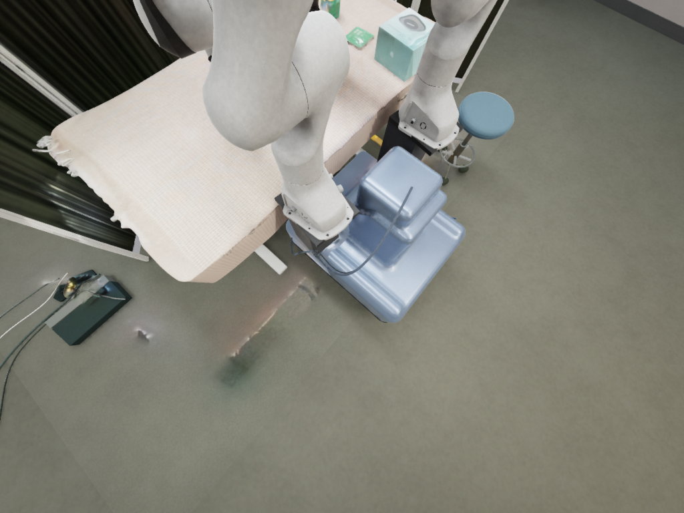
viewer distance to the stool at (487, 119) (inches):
43.8
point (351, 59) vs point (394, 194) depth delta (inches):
7.5
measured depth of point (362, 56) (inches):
33.1
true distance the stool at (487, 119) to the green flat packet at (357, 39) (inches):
30.1
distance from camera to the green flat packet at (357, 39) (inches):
33.6
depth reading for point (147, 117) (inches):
28.6
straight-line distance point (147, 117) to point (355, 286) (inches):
38.5
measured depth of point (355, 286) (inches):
37.5
